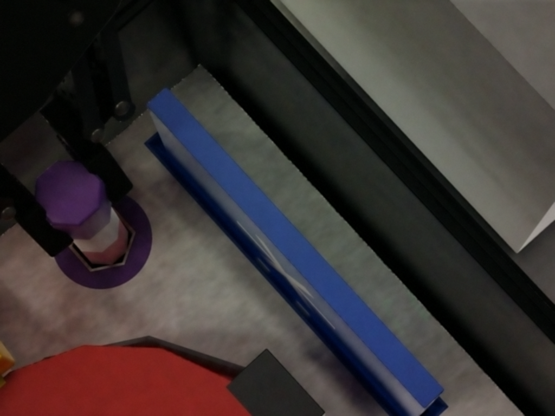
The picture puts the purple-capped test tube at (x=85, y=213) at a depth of forty-six centimetres.
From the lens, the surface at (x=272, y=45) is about forty-eight centimetres away.
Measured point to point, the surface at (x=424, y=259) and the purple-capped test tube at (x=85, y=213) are twelve centimetres apart.
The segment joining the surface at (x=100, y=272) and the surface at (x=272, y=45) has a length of ten centimetres.
